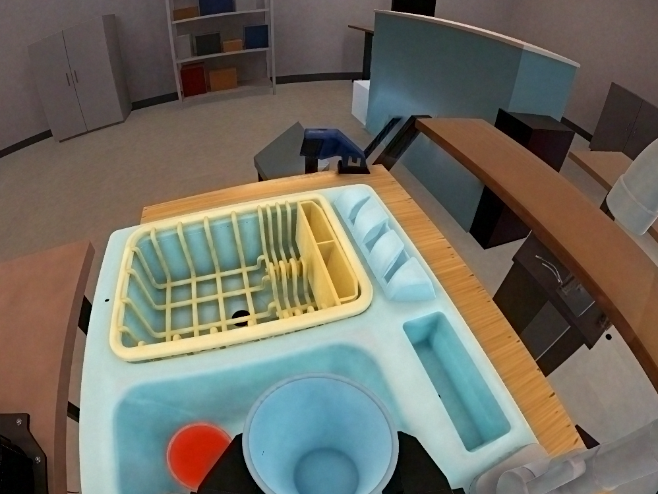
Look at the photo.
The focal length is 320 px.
Prompt: what is distance of the blue cup at (332,417) to the camera
(Unit: mm)
Response: The camera is 125 mm from the blue cup at (332,417).

Prompt: Straight-line distance, the blue cup at (332,417) to the point at (148,229), in mm?
Response: The distance is about 224 mm.

Prompt: what is distance of the yellow dish rack at (337,276) to the camera
(Unit: mm)
Response: 246 mm, roughly.

Prompt: what depth is the point at (16,320) at
(Unit: mm)
Response: Close to 281 mm.

Prompt: Estimate the true distance between the yellow dish rack at (337,276) and the point at (143,308). (Unit: mm)
Response: Best guess: 164 mm.

Prompt: From the camera, how far is the point at (143,308), in mm?
Response: Maybe 233 mm.

Prompt: What is the distance between the camera and the point at (438,126), in mm?
Response: The point at (438,126) sits about 463 mm away.

